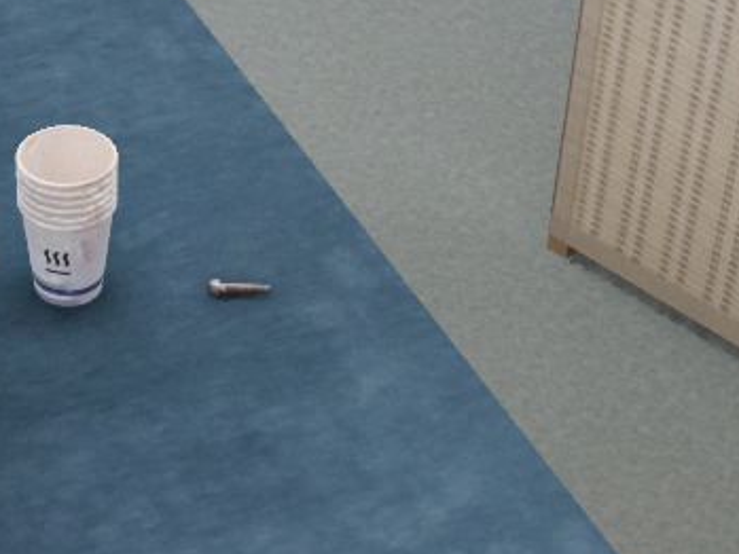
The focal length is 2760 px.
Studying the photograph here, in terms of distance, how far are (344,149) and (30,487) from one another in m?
1.616

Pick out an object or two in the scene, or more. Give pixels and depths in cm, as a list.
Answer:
- paper cup (49,151): 206.2 cm

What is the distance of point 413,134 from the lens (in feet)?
11.610

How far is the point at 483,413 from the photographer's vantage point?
2.022 meters

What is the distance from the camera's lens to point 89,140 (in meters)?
2.058

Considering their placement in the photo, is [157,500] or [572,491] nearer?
[157,500]

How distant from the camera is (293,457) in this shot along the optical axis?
77.67 inches

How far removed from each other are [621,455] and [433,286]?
1.140ft

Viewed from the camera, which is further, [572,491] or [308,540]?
[572,491]

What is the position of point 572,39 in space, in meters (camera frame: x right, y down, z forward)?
(0.272, -0.320, 3.726)

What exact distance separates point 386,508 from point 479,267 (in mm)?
1414

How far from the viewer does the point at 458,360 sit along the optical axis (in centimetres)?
206.6

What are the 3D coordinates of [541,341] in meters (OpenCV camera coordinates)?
(0.199, 0.075, 3.237)

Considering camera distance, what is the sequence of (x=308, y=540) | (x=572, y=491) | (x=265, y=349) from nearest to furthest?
1. (x=308, y=540)
2. (x=265, y=349)
3. (x=572, y=491)

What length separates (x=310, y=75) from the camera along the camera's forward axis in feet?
11.902

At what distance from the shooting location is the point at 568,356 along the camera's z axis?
3219 millimetres

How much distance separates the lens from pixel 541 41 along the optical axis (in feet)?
12.199

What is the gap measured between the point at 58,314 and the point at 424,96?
5.177ft
